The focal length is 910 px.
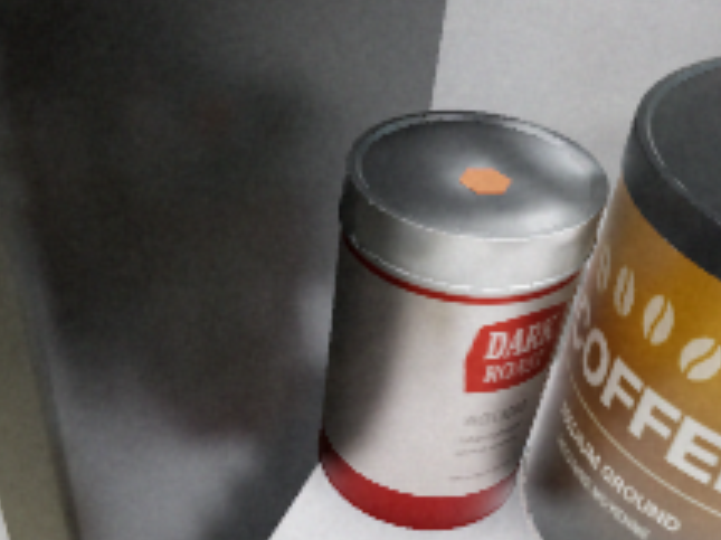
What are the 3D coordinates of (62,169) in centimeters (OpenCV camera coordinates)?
(-6.4, -2.2, 19.3)

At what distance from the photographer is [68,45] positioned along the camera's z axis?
0.185 meters

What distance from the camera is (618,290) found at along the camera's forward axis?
31.2 centimetres

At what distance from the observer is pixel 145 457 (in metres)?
0.270

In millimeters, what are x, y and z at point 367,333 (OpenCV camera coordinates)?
(2, 24, 334)

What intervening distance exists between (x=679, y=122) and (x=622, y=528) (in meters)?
0.138

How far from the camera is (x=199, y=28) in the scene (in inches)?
9.25

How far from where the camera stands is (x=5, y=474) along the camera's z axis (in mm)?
235

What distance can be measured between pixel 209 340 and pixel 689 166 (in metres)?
0.154

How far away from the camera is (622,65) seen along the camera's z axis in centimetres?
45.3

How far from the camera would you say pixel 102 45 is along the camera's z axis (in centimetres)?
19.6

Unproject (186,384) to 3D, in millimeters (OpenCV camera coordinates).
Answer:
(-56, 36, 284)

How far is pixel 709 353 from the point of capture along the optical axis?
0.281 m

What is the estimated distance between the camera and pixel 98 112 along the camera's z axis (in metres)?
0.201
